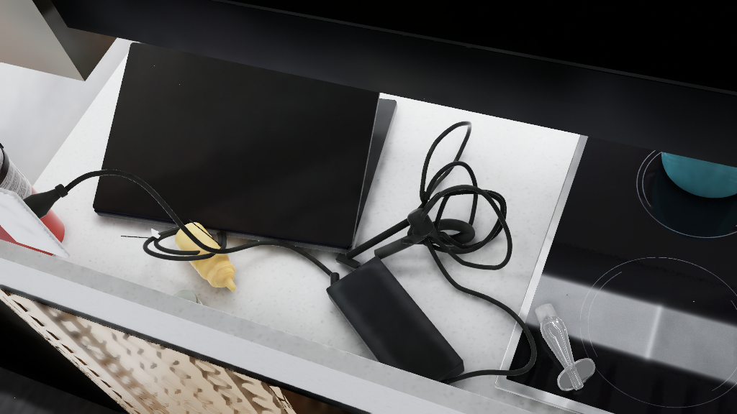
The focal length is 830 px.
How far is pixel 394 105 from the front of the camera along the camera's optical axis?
3.628 feet

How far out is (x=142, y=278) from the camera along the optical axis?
1.04m

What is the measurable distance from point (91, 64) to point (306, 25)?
0.20 meters

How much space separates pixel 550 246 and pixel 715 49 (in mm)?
639

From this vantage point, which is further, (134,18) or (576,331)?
(576,331)

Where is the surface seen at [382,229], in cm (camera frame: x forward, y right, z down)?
(101.9, 1.7, 2.8)

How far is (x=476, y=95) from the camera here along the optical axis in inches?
15.38

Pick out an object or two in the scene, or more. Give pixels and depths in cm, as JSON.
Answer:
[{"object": "yellow mustard bottle", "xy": [222, 271], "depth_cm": 98.3}, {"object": "laptop power adapter", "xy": [375, 314], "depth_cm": 92.7}]

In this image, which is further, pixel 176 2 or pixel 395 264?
pixel 395 264

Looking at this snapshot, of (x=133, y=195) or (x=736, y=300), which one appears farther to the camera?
(x=133, y=195)

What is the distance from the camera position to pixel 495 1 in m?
0.37

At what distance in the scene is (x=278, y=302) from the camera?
0.98 meters

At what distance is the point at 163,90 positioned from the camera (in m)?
1.09

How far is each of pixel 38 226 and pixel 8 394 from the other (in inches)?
53.77

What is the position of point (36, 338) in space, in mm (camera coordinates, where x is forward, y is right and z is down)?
(1444, -575, 228)

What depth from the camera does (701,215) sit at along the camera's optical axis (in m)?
0.95

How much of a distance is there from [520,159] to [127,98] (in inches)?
20.46

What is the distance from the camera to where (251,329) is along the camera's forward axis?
0.86 m
